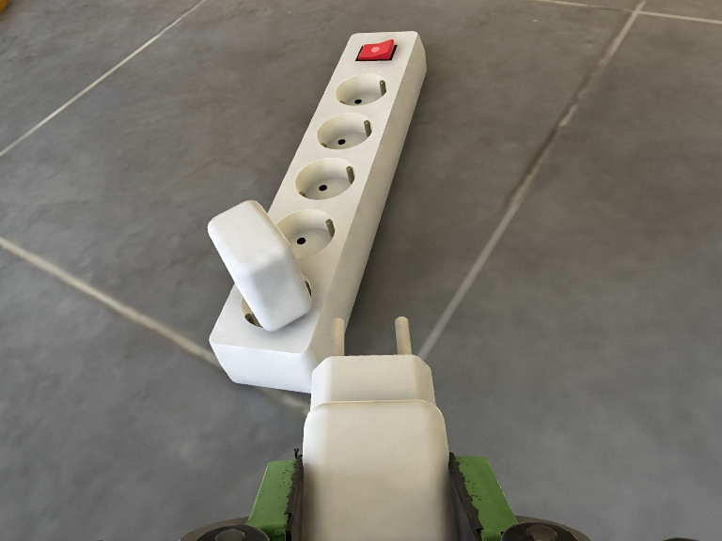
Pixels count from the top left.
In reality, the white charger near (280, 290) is 29 millimeters wide.
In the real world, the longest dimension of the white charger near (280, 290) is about 59 millimeters.
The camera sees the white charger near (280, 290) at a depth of 260 millimeters.
